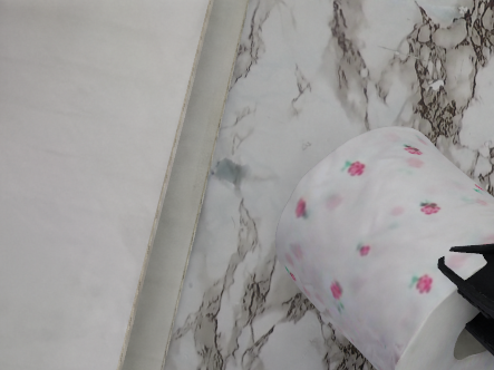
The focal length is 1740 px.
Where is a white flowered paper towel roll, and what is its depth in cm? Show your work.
Pixel: (355, 217)
Endpoints: (343, 334), (492, 196)
Apparent span = √((492 − 343)² + (334 − 196)²) = 203 px
True span ≈ 10.5 cm
Distance from the camera = focal length × true span ÷ apparent span = 1740 × 10.5 ÷ 203 = 90.0 cm
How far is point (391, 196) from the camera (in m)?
0.887
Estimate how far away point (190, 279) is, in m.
1.055
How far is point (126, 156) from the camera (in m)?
0.707
